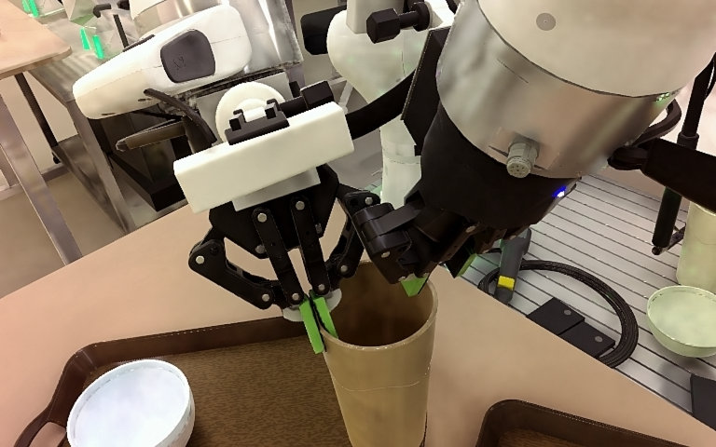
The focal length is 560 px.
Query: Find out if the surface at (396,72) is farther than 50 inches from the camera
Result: No.
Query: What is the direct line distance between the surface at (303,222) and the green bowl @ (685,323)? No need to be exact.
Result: 28 inches.
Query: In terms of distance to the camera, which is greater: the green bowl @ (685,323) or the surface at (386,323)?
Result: The green bowl @ (685,323).
